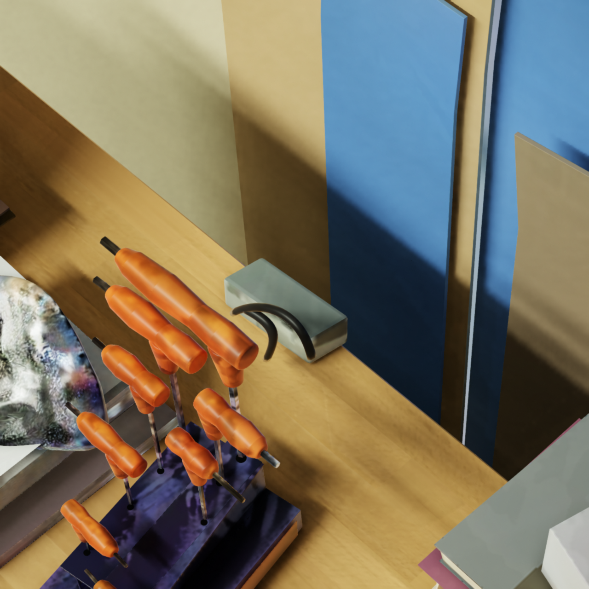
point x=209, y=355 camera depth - 5 feet.
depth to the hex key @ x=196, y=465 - 4 feet.
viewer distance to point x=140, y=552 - 4 feet.
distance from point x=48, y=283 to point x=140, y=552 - 1 foot.
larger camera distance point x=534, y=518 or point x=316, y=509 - Point x=316, y=509.
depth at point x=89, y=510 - 5 feet.
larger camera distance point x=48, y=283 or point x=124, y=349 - Point x=48, y=283.
